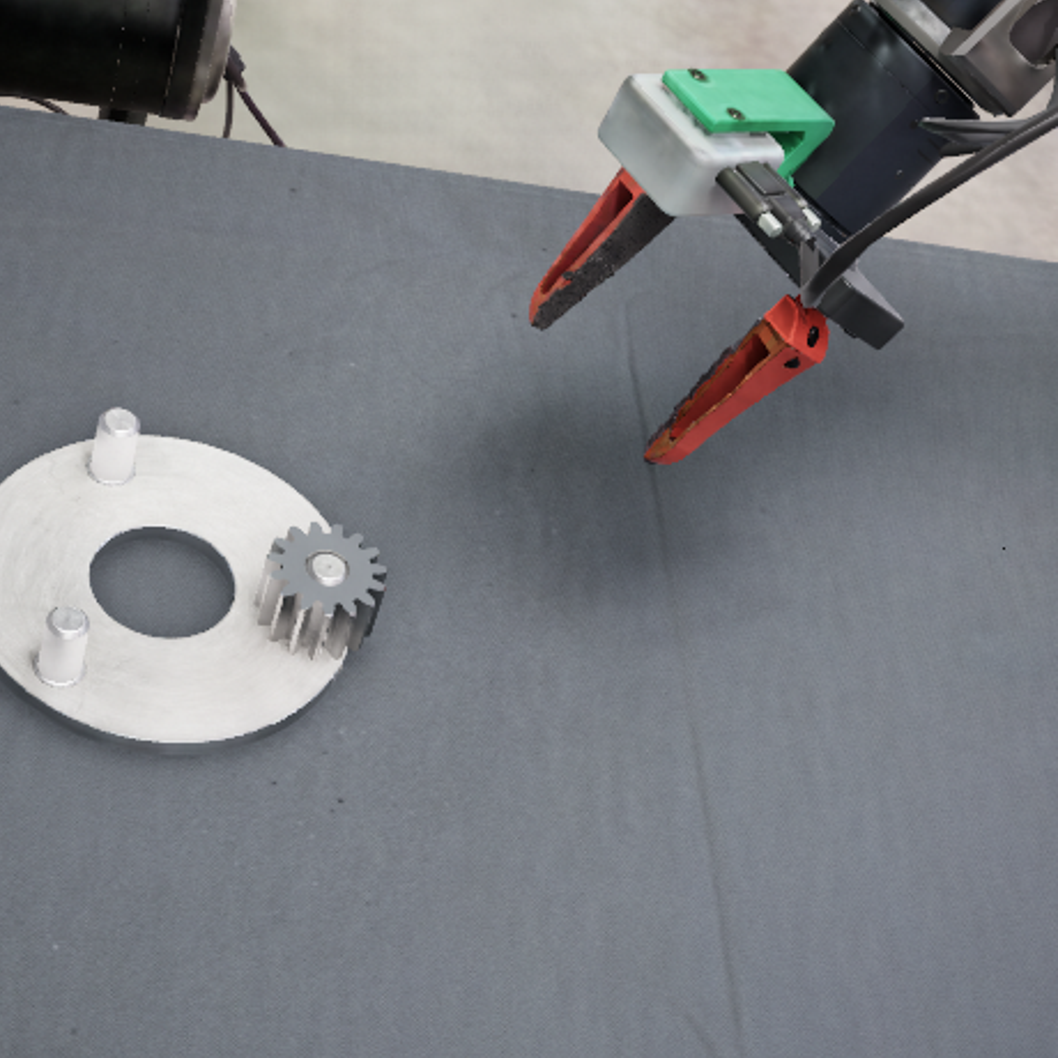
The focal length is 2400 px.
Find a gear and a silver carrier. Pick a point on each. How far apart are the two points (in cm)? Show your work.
Gear: pixel (297, 610), depth ≈ 81.5 cm
Silver carrier: pixel (51, 537), depth ≈ 83.3 cm
Difference across the image ≈ 9.0 cm
Depth difference = 83.3 - 81.5 = 1.8 cm
Straight-line distance = √(difference across the image² + depth difference²) = √(9.0² + 1.8²) = 9.2 cm
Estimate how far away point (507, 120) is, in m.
2.551
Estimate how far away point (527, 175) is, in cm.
249.6
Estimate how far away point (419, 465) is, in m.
0.910
